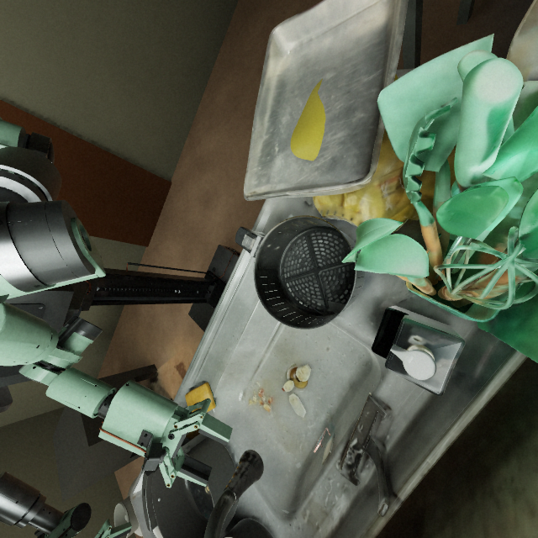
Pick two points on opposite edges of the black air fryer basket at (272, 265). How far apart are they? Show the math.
True span ≈ 22.3 cm
Edges: (286, 219), (328, 323)
Span in pixels = sqrt((328 - 286)^2 + (323 - 219)^2) = 112 px
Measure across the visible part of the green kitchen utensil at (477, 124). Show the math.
True span ≈ 9.2 cm
Edges: (456, 181), (502, 58)
Span in pixels = sqrt((502 - 456)^2 + (181 - 58)^2) = 131 px
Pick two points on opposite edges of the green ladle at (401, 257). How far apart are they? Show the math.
True span ≈ 2.6 cm
Edges: (396, 275), (409, 237)
Span in pixels = sqrt((409 - 396)^2 + (275 - 237)^2) = 40 px
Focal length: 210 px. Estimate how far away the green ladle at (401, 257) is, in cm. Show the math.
Distance from the camera = focal length * true span / span in pixels = 210 * 2.6 / 40 = 13.7 cm
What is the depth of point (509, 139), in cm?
14.3
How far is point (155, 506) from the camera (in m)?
0.561
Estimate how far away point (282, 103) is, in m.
0.477
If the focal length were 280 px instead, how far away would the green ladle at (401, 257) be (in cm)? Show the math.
Distance from the camera = focal length * true span / span in pixels = 280 * 2.6 / 40 = 18.2 cm
